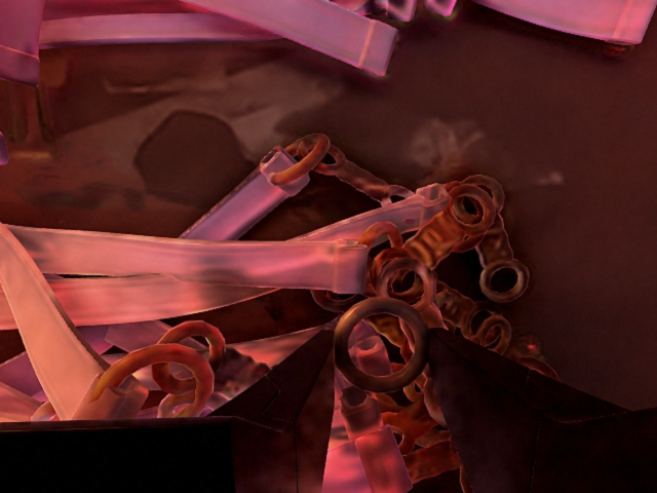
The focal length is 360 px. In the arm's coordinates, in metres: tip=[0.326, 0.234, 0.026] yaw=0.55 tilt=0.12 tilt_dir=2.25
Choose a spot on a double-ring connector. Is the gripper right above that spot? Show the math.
Double-ring connector: at (494, 239)
Spot straight below the gripper: (367, 308)
Offset right in the image ≈ 0.053 m
Offset up in the image ≈ 0.027 m
Image right, in the arm's axes = (cos(yaw), sin(yaw)) = (cos(0.55), sin(0.55)) = (0.853, 0.523)
Image up, in the arm's axes = (-sin(yaw), cos(yaw)) = (-0.523, 0.853)
Move = offset right · image right + offset up · image up = 0.053 · (0.853, 0.523) + 0.027 · (-0.523, 0.853) = (0.031, 0.051) m
Goal = tip + move = (0.326, 0.234) + (0.031, 0.051) = (0.357, 0.285) m
Distance to move = √(0.031² + 0.051²) = 0.060 m
Lined up (within 0.02 m)? 0.060 ≥ 0.02, so no
